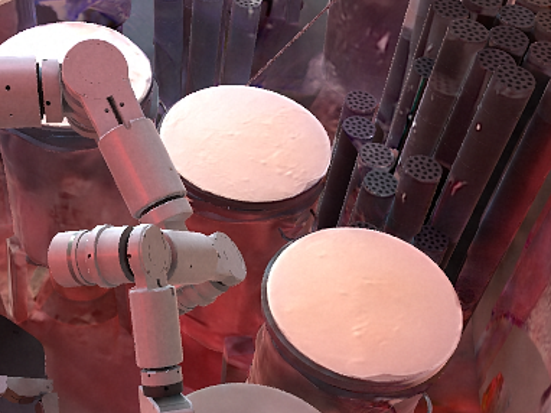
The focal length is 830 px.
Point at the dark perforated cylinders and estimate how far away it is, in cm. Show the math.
Pixel: (413, 91)
Edge pixels: (391, 151), (426, 56)
Size in pixels = sqrt((426 - 391)^2 + (151 - 56)^2) = 101 px
True size ≈ 25.8 cm
Distance = focal length * true size / size in pixels = 830 * 25.8 / 101 = 212.0 cm
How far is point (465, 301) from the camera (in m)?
2.339
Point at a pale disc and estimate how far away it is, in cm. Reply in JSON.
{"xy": [198, 133], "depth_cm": 187.4}
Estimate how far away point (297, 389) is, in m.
1.626
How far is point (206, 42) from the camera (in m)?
2.612
